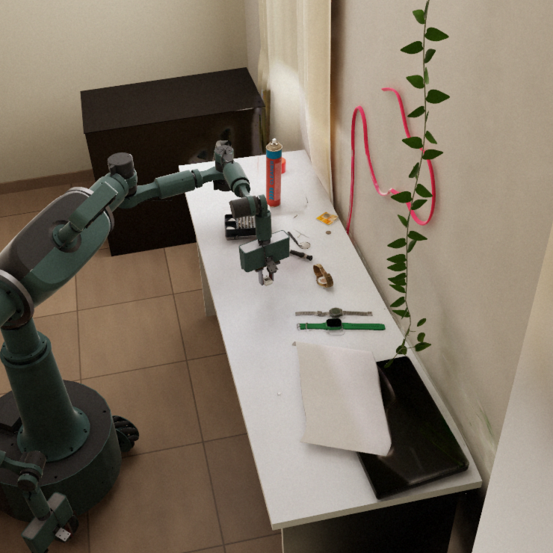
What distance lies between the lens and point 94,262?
3.81m

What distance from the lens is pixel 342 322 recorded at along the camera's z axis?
7.573ft

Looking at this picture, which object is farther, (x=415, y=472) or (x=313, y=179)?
(x=313, y=179)

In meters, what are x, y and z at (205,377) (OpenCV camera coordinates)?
(-0.296, 0.417, 3.178)

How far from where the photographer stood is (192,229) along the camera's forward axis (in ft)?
12.64

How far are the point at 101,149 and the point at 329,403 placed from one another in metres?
1.95

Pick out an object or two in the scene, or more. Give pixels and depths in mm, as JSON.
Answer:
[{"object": "green smartwatch", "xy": [327, 326], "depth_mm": 2275}, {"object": "black closed laptop", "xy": [432, 442], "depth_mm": 1916}]

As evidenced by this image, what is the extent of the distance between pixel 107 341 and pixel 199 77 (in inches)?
54.49

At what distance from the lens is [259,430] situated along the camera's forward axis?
78.67 inches

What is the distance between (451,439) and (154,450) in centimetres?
134.2

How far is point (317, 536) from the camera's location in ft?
6.28

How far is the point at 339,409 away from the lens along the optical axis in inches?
78.85

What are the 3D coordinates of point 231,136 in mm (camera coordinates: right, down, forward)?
(-210, -649, 3584)

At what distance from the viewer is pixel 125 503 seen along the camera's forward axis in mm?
2708

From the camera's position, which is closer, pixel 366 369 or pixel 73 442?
pixel 366 369

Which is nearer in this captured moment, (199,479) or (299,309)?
(299,309)

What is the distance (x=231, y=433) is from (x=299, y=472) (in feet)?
3.56

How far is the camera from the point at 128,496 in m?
2.73
